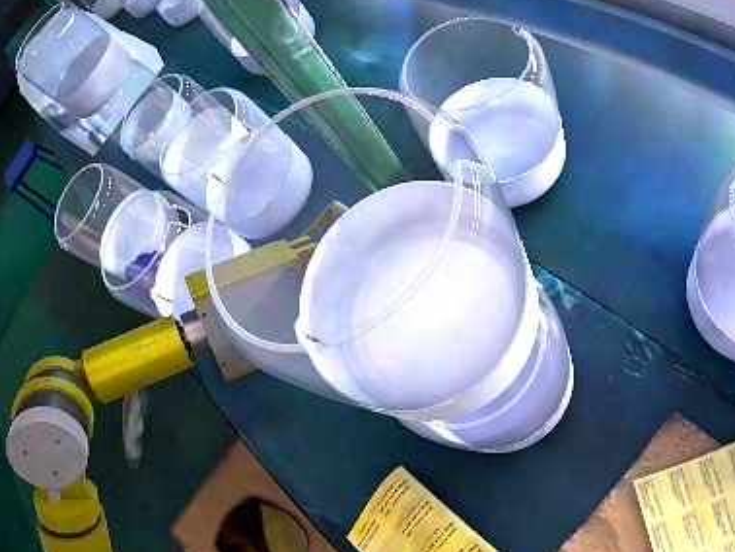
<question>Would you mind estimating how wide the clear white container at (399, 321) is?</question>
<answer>0.215 m</answer>
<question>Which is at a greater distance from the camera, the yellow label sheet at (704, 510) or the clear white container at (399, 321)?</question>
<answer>the yellow label sheet</answer>
